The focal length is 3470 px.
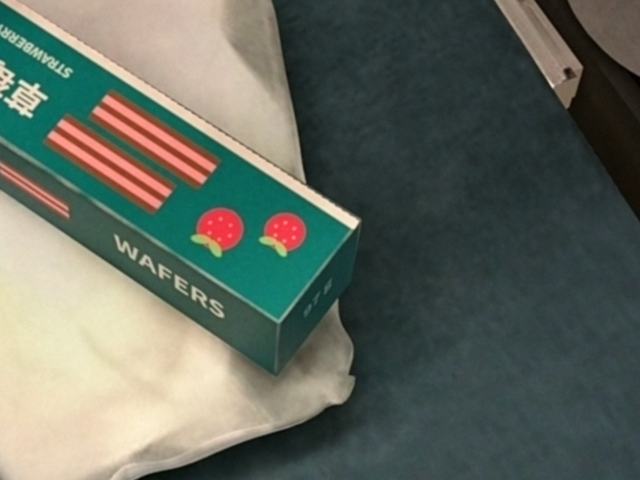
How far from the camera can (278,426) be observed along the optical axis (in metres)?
1.43

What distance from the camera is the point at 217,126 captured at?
4.883ft

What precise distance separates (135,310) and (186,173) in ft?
0.22

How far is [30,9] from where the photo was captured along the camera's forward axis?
1444 mm

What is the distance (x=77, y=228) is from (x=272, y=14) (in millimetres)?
156

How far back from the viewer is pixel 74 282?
1.44 meters

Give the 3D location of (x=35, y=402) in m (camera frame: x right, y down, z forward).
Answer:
(-0.118, 0.067, 1.434)

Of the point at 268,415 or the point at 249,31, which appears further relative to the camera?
the point at 249,31

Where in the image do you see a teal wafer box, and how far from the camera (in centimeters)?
(246, 260), 139.3 centimeters

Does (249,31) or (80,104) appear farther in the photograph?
(249,31)

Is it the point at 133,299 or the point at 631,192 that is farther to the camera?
the point at 631,192

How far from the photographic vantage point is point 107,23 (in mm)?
1508

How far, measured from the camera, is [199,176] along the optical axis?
141.0cm

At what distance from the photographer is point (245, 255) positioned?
4.574 ft

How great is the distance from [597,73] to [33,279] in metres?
0.29

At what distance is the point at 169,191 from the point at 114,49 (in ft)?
0.38

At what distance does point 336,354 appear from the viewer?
145.1cm

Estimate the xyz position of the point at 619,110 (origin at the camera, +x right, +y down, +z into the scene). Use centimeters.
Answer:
(13.5, -5.8, 156.6)
